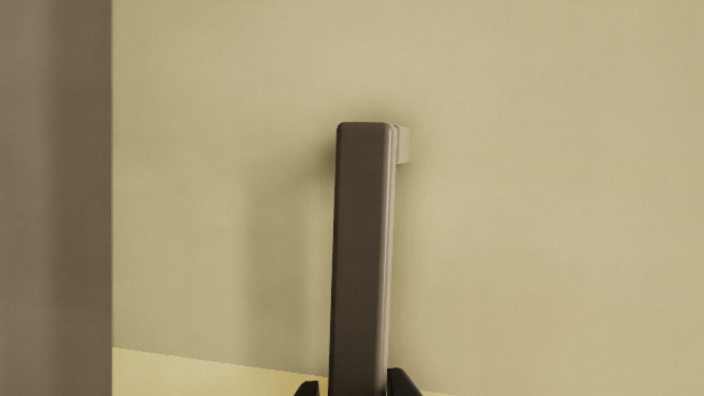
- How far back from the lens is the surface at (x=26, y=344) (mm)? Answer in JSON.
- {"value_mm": 217}
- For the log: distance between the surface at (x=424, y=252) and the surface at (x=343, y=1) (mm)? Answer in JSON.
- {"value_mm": 55}
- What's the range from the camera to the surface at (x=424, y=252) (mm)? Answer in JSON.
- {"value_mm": 116}
